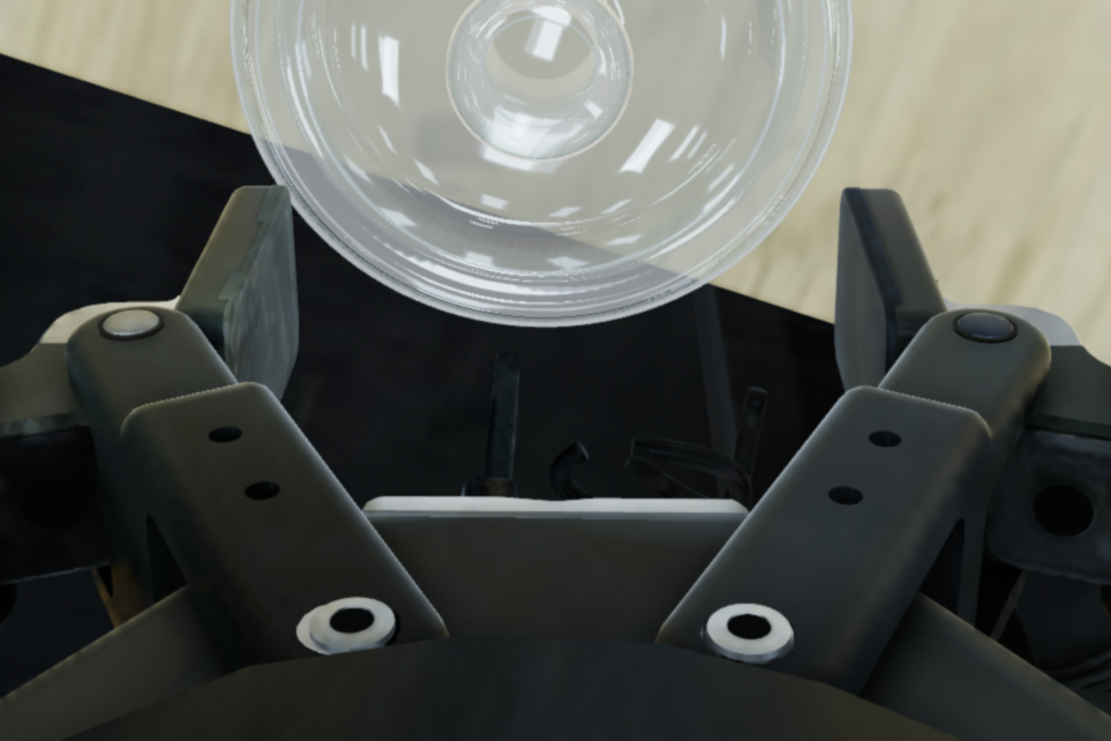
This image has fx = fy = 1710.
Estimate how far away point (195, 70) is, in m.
0.26
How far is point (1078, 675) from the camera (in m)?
1.18
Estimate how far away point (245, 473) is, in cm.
12.3
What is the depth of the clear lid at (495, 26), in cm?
24.1
